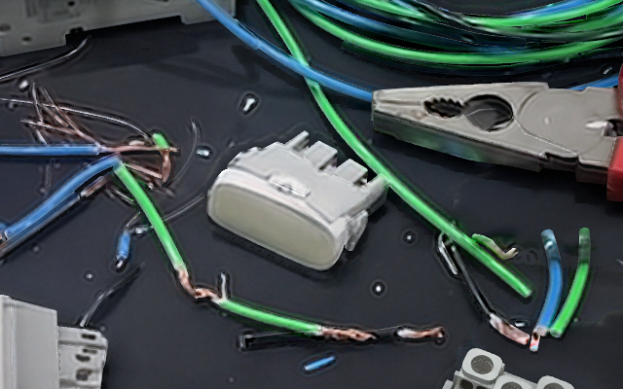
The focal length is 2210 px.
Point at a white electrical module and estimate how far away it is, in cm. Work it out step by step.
Position in the image: (263, 184)
Opposite edges: (231, 161), (363, 233)
Apparent size = sqrt((363 - 231)^2 + (233 - 161)^2) = 150 px
True size ≈ 4.3 cm
Distance = focal length * true size / apparent size = 2210 * 4.3 / 150 = 63.4 cm
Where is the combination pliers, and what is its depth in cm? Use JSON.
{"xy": [527, 122], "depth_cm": 64.1}
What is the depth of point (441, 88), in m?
0.650
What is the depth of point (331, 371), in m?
0.612
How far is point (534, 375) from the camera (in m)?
0.612
